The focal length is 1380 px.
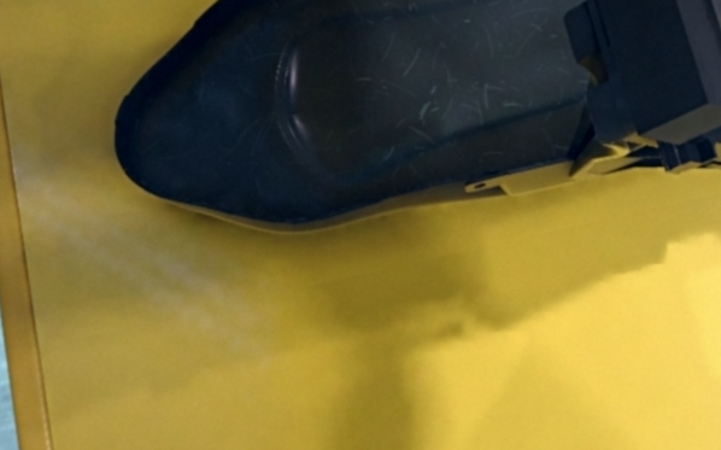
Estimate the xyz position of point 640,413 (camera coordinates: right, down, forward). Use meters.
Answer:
(0.127, 0.085, 0.622)

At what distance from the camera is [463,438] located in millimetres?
630

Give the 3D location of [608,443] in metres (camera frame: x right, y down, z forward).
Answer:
(0.112, 0.098, 0.621)

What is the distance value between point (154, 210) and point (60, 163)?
0.182 feet

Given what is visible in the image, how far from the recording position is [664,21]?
1.359 feet

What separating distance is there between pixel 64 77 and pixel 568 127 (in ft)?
0.840

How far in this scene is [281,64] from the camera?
65.7 cm

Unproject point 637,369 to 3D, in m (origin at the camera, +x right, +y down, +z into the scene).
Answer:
(0.126, 0.066, 0.626)

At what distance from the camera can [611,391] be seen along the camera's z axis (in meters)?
0.626

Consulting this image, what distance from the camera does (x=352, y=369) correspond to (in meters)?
0.644

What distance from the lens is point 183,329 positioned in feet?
2.162

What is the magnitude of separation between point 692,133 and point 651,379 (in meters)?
0.221

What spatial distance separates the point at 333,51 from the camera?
65.9 cm

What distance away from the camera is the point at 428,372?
63.9 cm

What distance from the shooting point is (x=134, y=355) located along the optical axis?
0.659 metres

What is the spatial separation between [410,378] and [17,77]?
0.830 ft

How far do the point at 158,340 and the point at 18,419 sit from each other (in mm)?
77

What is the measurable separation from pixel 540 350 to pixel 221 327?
0.152 m
